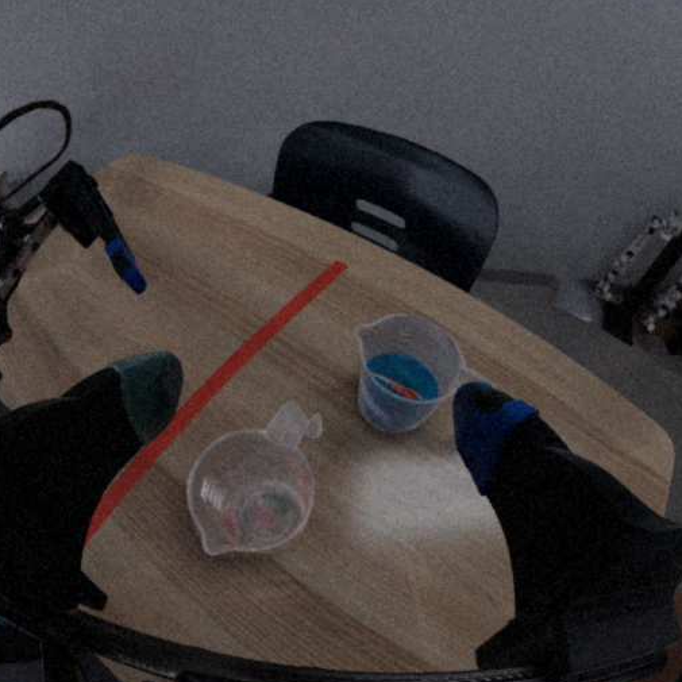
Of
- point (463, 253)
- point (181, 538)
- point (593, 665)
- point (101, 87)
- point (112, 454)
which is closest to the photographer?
point (593, 665)

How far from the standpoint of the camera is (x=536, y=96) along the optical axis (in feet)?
2.94

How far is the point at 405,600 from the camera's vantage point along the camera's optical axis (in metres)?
0.27

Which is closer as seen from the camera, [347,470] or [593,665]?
[593,665]

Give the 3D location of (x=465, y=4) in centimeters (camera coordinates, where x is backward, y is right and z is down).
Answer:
(-68.9, 30.5, -90.0)

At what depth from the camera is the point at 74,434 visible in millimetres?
80

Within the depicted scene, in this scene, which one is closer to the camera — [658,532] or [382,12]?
[658,532]

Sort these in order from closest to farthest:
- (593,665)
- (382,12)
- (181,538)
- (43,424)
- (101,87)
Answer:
(593,665), (43,424), (181,538), (382,12), (101,87)

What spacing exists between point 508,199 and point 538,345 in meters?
1.01

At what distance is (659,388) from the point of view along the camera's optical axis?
1313 millimetres

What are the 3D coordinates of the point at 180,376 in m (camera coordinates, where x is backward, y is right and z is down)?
(-0.118, -0.054, 0.010)

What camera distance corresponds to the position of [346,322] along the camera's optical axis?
450 millimetres

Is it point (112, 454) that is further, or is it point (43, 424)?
point (112, 454)

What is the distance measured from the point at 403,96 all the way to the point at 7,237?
3.511 ft

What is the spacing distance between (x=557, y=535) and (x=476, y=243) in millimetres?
571

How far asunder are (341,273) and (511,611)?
0.44m

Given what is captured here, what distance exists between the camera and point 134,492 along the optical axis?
1.042 feet

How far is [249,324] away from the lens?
442mm

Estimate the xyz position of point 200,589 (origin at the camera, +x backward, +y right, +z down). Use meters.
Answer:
(-0.269, -0.129, 0.216)

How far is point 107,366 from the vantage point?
0.314 ft

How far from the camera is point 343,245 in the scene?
1.750 ft

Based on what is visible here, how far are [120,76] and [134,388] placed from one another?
45.66 inches

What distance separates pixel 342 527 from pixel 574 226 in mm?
1528
